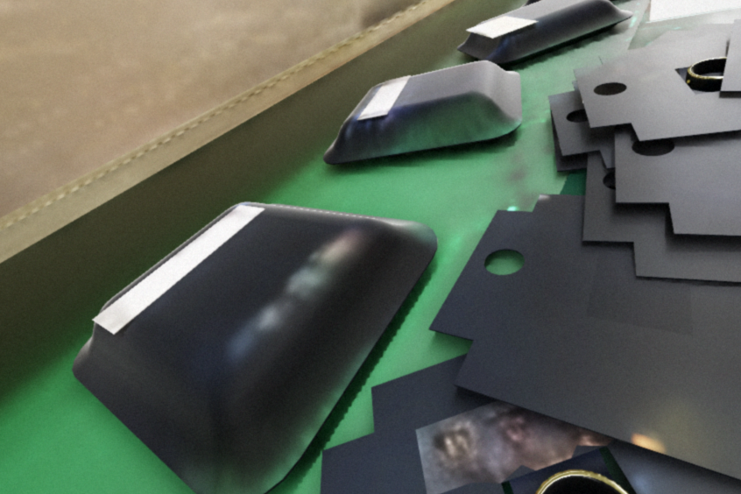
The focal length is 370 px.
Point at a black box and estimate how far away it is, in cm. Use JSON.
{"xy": [417, 119], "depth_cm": 23.8}
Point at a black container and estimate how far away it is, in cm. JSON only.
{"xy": [248, 399], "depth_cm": 10.6}
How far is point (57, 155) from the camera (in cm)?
35.0
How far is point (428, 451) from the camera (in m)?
0.099
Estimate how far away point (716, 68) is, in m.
0.184
